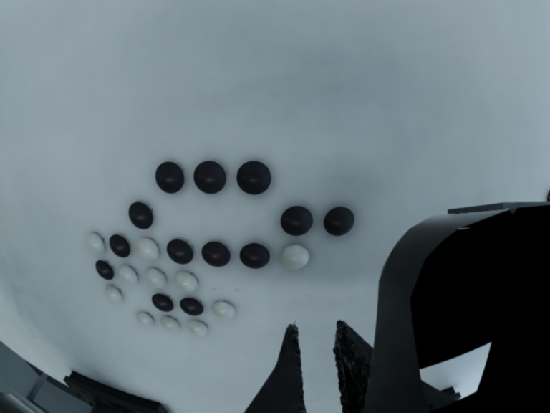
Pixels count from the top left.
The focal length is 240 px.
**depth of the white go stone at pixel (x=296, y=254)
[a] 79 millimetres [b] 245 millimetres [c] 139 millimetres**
[c]

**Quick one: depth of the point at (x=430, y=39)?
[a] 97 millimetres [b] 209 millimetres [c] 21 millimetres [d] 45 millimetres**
[a]

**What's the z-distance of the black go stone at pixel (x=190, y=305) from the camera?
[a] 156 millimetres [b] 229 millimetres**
[a]

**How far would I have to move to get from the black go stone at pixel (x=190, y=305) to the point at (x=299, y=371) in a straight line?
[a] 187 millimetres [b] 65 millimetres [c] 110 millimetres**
[c]

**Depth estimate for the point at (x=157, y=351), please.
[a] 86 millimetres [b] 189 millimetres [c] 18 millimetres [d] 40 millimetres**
[b]

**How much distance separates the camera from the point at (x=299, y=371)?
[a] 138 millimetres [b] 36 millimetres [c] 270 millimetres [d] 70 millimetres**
[d]

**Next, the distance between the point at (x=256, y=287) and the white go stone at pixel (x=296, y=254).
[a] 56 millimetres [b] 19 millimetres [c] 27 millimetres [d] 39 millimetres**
[d]

